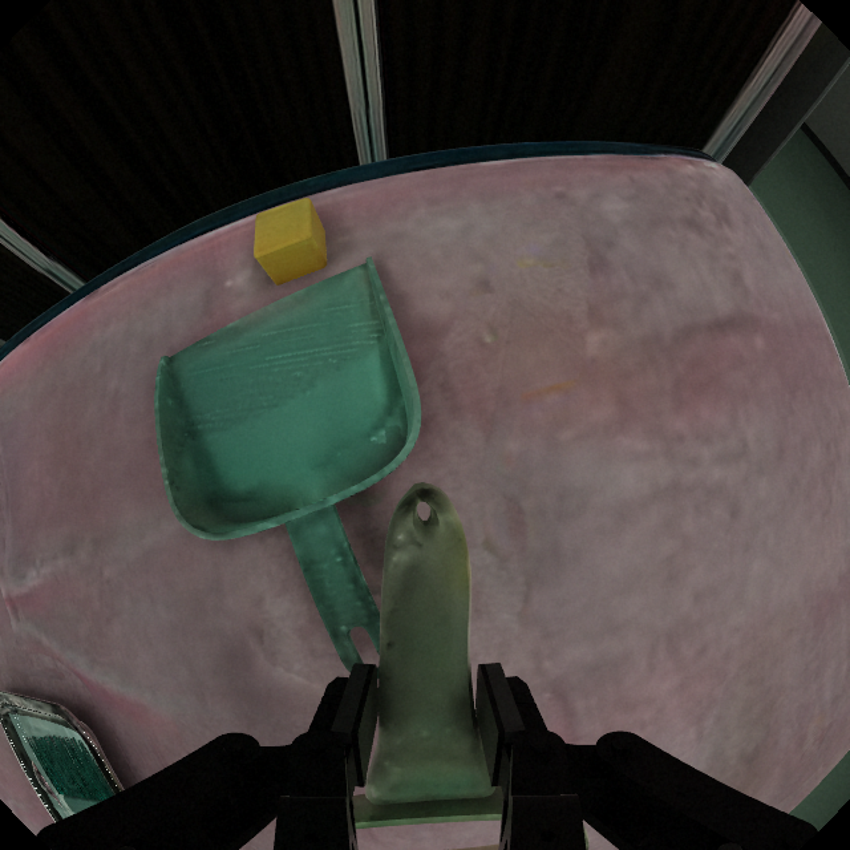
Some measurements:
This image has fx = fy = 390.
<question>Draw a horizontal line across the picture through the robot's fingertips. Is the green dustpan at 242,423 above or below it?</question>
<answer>In the picture, the green dustpan at 242,423 is above the robot's fingertips.</answer>
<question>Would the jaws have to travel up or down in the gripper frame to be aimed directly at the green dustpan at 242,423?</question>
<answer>Go up.</answer>
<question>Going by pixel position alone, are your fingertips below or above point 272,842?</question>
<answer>In the image, the fingertips are above point 272,842.</answer>
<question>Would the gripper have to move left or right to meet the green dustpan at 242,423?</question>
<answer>Left, no doubt.</answer>
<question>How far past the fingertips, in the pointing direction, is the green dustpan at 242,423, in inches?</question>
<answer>Roughly 3.6 inches.</answer>
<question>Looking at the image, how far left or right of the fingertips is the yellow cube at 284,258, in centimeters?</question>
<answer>Close to 8.1 centimeters to the left.</answer>
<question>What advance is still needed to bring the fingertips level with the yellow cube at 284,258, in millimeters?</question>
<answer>Looks like 90 millimeters.</answer>
